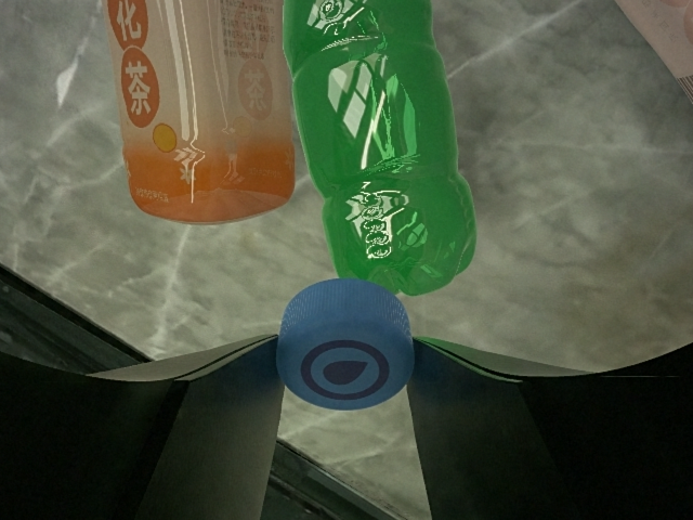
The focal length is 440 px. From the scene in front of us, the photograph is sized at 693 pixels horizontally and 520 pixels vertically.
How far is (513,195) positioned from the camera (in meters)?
0.20

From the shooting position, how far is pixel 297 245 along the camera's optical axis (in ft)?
0.74

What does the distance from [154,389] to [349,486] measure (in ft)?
0.86

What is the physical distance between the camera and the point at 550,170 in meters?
0.20

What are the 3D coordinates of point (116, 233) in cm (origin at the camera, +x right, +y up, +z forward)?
(-12.4, 1.4, 23.5)

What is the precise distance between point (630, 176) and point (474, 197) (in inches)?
2.68

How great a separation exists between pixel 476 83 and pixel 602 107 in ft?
0.18

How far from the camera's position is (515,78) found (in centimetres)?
18.6

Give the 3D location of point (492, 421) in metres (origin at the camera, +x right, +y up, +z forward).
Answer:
(0.017, -0.019, 0.051)

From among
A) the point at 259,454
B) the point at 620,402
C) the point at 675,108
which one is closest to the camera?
the point at 620,402

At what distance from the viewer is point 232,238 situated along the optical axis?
22.8cm

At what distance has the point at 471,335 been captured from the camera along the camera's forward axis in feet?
0.76

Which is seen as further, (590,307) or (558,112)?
(590,307)

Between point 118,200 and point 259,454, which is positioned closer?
point 259,454

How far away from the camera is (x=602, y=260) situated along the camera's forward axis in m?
0.21

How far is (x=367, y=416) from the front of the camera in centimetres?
26.0
